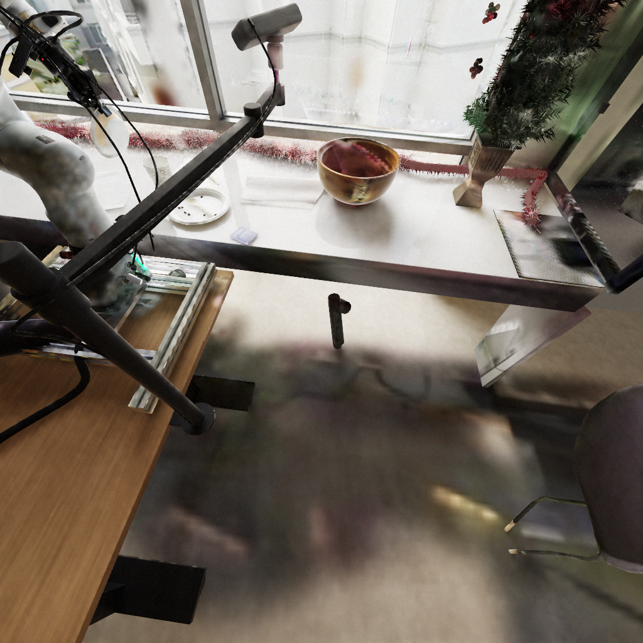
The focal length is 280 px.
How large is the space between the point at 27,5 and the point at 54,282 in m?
1.001

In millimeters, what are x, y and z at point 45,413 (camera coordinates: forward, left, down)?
(645, 640, 213)

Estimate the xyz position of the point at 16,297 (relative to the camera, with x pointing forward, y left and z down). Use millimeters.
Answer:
(257, 282, -22)

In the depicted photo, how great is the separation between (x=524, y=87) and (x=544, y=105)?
0.087m

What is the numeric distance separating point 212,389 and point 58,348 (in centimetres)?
73.5

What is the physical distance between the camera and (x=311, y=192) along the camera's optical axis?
1099 millimetres

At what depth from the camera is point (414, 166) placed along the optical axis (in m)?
1.196

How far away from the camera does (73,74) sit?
0.781 m

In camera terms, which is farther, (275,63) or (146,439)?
(146,439)

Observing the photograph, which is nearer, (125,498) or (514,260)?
(125,498)

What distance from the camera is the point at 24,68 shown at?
727mm

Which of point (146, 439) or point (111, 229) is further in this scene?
point (146, 439)

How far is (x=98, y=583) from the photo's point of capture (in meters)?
0.493

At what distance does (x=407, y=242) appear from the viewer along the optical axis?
96.5 cm

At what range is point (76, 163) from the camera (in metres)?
0.536

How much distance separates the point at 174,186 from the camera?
38.6 cm

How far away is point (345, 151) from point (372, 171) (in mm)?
132
